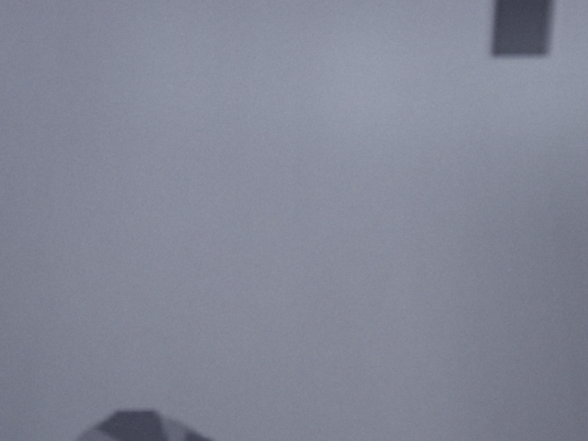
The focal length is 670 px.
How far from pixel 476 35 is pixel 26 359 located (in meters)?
0.05

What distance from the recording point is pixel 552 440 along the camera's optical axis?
0.06m

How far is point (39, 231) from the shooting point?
5.6 cm

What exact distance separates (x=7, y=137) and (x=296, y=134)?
0.077 feet

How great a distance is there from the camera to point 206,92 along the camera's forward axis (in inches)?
2.12

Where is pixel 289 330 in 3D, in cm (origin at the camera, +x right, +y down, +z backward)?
(0.0, 1.0, -6.0)

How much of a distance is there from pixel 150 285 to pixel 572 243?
0.04 metres

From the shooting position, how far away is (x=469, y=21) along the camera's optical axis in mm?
53

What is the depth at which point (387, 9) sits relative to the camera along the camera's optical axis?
53mm

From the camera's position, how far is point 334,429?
6.3 centimetres

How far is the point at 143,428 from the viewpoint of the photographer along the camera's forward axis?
6.2 cm

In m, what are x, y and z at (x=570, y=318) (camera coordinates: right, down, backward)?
(0.025, 0.009, -0.060)

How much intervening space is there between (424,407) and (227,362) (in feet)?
0.06

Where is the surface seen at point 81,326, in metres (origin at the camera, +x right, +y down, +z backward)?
(-0.019, 0.009, -0.059)

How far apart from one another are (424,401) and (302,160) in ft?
0.08

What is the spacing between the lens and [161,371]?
0.198ft

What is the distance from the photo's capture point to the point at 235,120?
5.4cm
